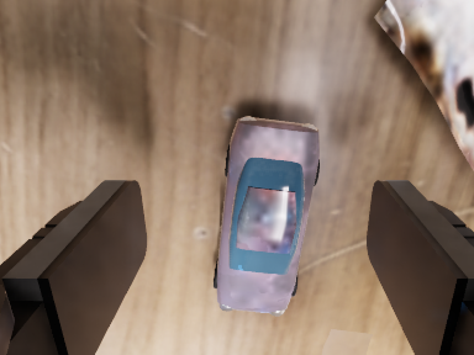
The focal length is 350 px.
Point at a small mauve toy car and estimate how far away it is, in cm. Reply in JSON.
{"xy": [264, 223], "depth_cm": 10.4}
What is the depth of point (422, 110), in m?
0.114
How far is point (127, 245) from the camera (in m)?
0.078
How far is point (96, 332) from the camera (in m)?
0.064
